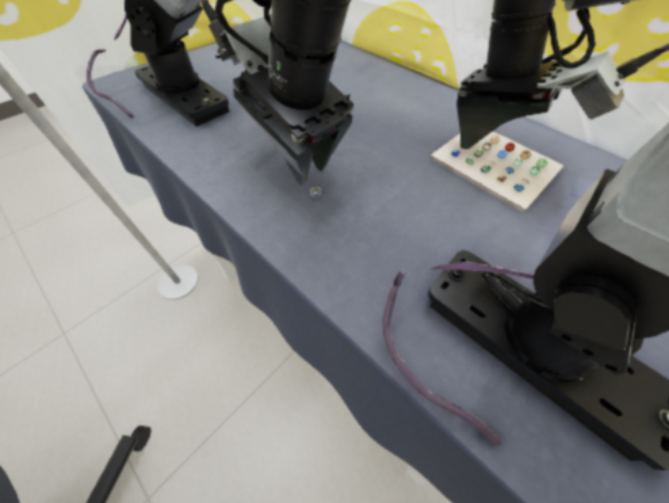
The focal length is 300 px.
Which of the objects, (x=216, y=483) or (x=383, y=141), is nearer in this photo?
(x=383, y=141)

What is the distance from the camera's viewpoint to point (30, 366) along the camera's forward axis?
0.98 metres

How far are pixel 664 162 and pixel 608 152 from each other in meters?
0.46

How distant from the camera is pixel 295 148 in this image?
0.28m

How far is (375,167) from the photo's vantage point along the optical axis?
41.9 cm

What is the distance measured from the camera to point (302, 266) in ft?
1.08

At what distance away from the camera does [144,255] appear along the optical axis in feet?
3.95

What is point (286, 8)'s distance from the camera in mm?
193

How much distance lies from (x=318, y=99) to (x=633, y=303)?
267 millimetres

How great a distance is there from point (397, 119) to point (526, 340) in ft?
1.26

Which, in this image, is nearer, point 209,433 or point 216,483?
point 216,483

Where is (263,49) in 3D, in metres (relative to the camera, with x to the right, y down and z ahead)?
(-0.072, -0.206, 0.284)

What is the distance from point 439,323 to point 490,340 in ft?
0.16

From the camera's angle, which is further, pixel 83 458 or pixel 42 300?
pixel 42 300

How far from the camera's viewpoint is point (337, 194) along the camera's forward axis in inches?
15.30

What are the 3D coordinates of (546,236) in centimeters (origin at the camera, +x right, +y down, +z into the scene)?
(25.7, -2.0, 35.5)

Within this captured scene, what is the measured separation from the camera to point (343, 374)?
0.35 metres
